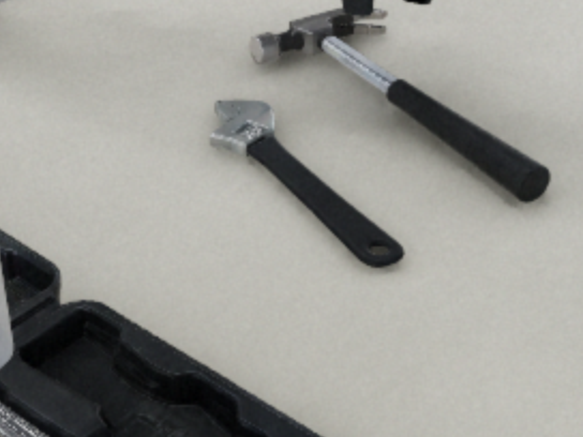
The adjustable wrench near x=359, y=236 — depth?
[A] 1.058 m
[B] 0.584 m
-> B
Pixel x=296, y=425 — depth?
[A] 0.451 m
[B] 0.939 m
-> A
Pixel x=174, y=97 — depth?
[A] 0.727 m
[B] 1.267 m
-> A
